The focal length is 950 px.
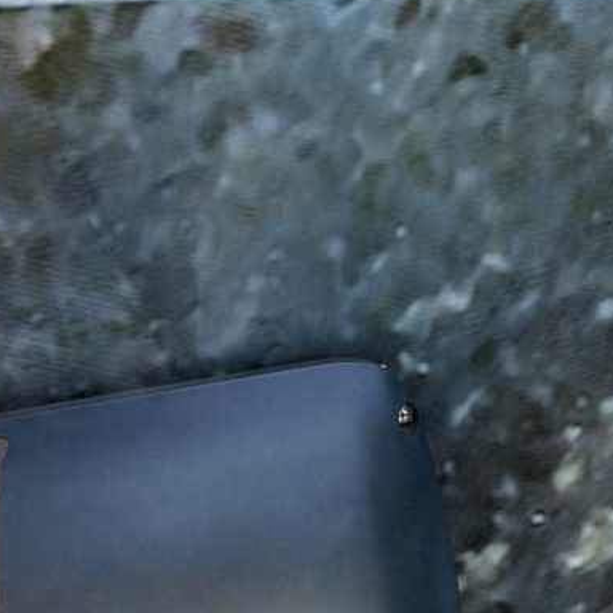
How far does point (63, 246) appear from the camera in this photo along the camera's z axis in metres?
0.218

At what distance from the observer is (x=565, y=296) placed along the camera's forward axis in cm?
23.4

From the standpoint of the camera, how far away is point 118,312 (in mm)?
220

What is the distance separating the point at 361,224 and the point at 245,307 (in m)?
0.034

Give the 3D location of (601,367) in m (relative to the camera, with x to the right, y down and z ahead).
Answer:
(0.072, 0.015, 0.236)

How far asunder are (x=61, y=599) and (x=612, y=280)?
14.8 cm

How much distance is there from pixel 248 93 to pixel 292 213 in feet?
0.098

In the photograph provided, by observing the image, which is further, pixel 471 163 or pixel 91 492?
pixel 471 163

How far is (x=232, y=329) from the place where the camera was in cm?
22.3

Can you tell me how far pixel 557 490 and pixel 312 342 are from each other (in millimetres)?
72

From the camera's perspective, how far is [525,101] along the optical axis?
0.232m

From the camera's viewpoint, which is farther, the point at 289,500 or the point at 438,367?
the point at 438,367

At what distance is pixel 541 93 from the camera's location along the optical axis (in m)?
0.232

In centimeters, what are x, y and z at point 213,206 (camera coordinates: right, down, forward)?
(-2.2, -2.3, 22.2)

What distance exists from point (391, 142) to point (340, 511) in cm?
8.9

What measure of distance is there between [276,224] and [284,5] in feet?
0.167

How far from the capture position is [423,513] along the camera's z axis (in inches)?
7.93

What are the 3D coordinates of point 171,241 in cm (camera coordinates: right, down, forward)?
(-3.2, -1.5, 22.1)

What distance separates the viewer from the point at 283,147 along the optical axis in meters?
0.224

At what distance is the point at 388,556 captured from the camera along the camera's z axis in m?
0.192

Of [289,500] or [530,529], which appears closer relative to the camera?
[289,500]
